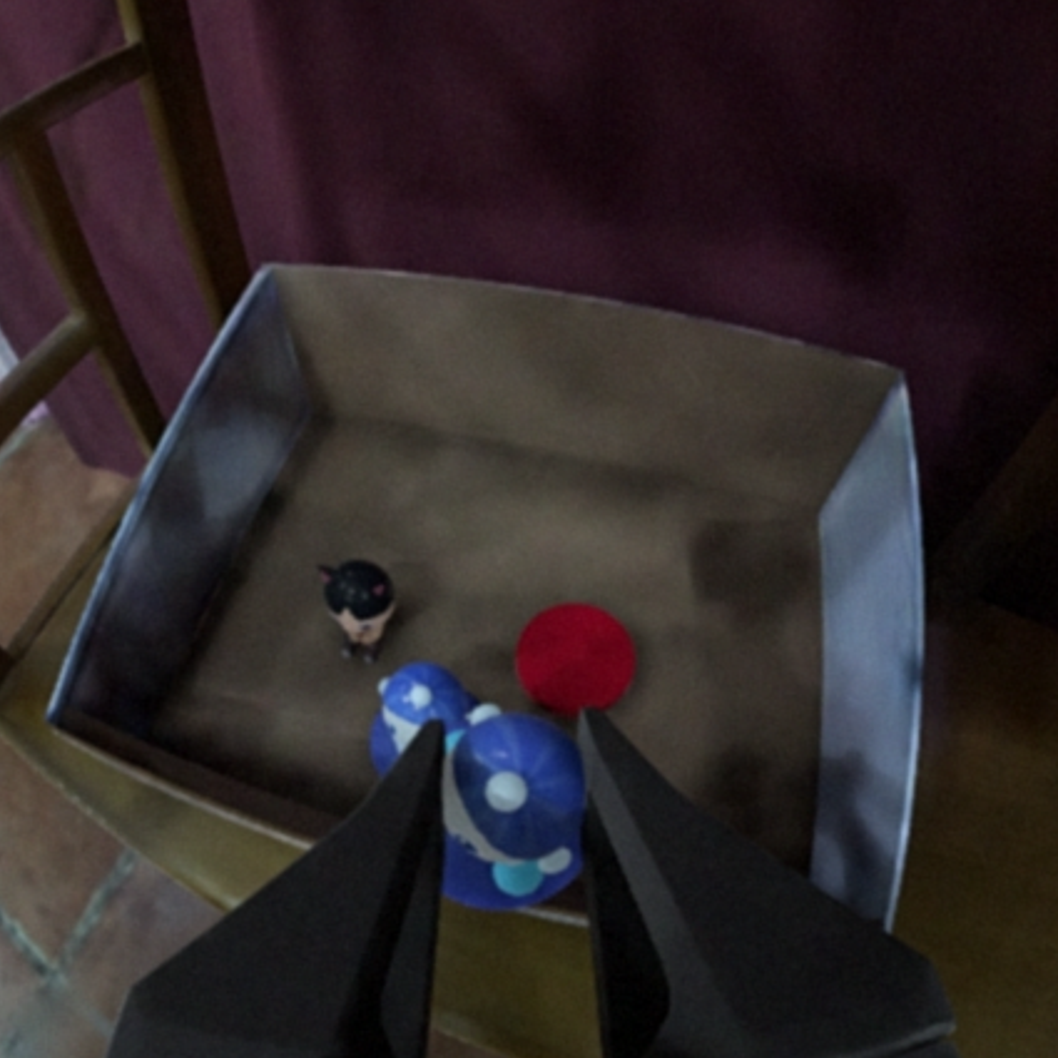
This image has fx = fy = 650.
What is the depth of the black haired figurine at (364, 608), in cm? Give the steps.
True size ≈ 2.1 cm
Endpoints: (334, 615), (393, 603)
Size in the image = √((393 - 334)² + (615 - 603)²) = 60 px
Distance = focal length · true size / size in the image = 650 · 2.1 / 60 = 22.8 cm
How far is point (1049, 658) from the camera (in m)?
0.232
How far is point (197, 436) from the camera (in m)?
0.231
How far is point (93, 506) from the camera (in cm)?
75.5
